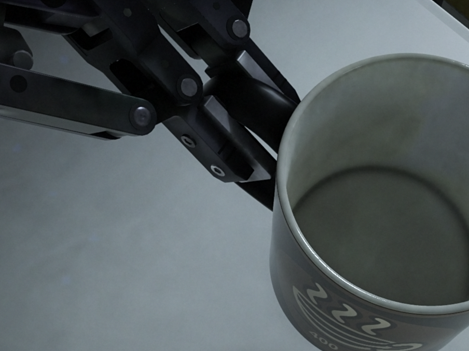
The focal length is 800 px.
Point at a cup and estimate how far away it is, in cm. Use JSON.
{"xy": [392, 235], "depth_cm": 32.5}
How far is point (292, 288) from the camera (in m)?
0.282
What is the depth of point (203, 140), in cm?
26.5
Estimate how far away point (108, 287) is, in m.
0.398
